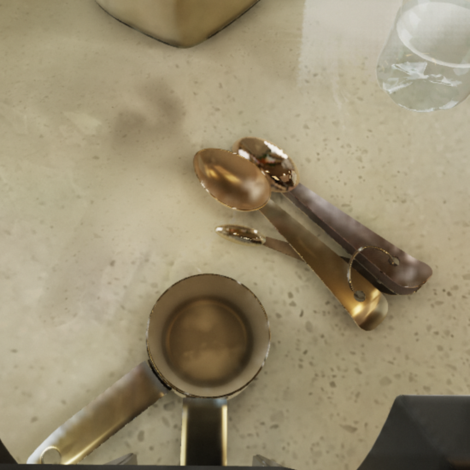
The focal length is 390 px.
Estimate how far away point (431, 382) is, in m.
0.20
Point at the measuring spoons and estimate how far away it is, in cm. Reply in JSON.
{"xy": [237, 174], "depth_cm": 24.1}
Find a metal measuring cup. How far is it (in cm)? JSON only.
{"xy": [138, 399], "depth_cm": 16.8}
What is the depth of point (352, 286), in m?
0.20
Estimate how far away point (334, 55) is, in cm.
28.8
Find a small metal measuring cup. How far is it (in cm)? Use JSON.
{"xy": [186, 348], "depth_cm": 19.9}
